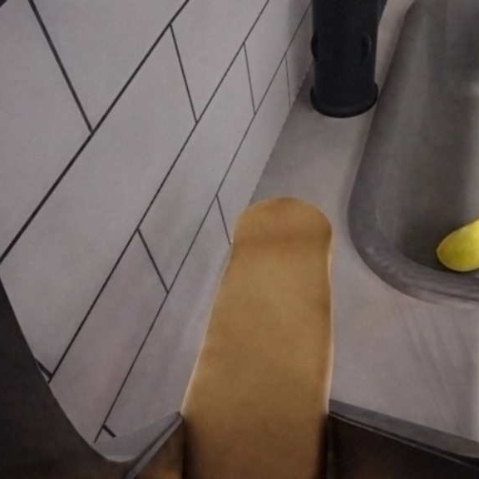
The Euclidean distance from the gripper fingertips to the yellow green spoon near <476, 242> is 18.8 centimeters.
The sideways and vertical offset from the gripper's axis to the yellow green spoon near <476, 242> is 12.5 centimeters to the right and 2.5 centimeters down.
